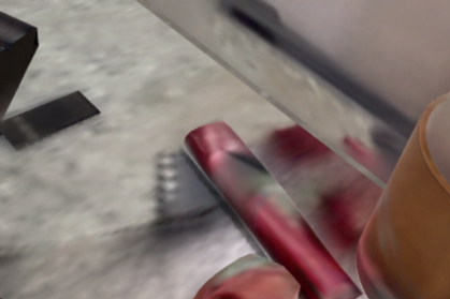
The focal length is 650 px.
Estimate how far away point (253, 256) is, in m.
0.281
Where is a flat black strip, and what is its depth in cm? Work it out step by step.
Pixel: (17, 125)
Edge pixels: (4, 136), (91, 102)
Size in the image = √((91 − 4)² + (136 − 102)²) = 93 px
True size ≈ 4.7 cm
Distance = focal length × true size ÷ size in the image = 650 × 4.7 ÷ 93 = 32.8 cm
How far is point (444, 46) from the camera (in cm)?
30.7
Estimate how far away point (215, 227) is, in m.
0.299
